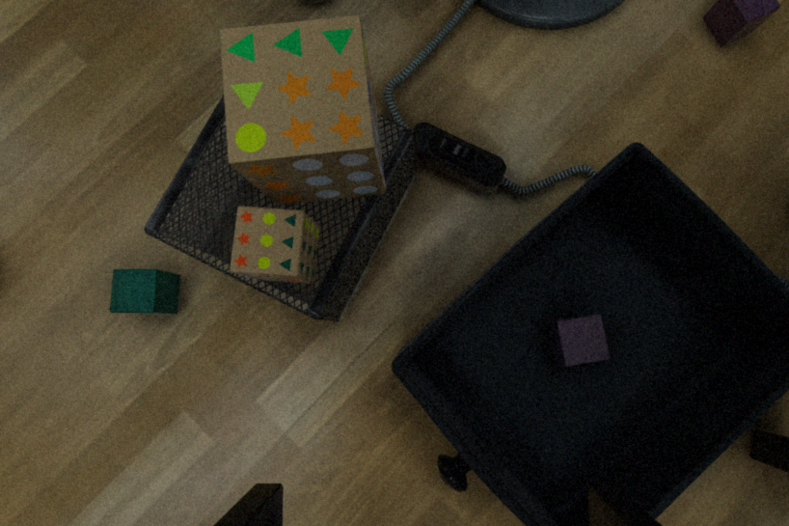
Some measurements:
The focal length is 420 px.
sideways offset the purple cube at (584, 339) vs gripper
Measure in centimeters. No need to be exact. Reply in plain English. Taken left-right from the claw, the purple cube at (584, 339) is located 9 cm to the right.
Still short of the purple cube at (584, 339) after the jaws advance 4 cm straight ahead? Yep
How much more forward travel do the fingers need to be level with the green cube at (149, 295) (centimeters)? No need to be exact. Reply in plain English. Along the tool axis, the green cube at (149, 295) sits beyond the tool tip by 11 cm.
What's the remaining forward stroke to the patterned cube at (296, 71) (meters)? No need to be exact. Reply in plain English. Depth-wise, along the approach, the patterned cube at (296, 71) lies in front of the fingers by 0.02 m.
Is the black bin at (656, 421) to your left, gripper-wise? Nope
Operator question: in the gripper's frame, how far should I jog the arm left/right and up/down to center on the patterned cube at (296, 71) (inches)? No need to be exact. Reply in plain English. Aligning the claw with the patterned cube at (296, 71) in the end effector's frame takes 2 in to the left and 6 in up.
